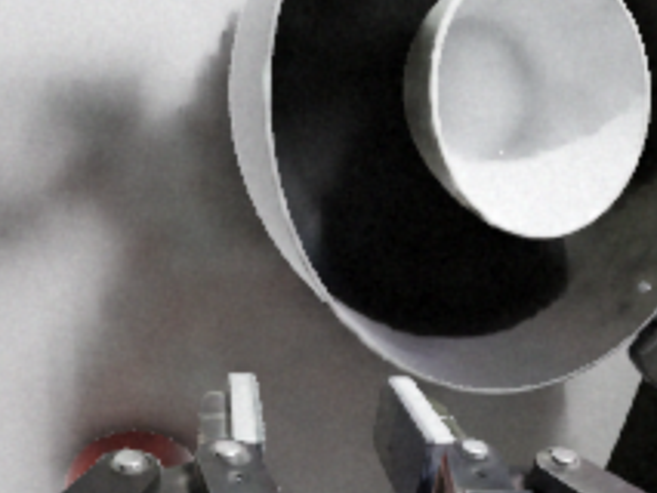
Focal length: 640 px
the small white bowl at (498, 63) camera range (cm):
33.8
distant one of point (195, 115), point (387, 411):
point (195, 115)
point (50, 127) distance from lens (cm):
27.7
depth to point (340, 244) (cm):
33.6
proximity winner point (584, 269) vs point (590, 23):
point (590, 23)
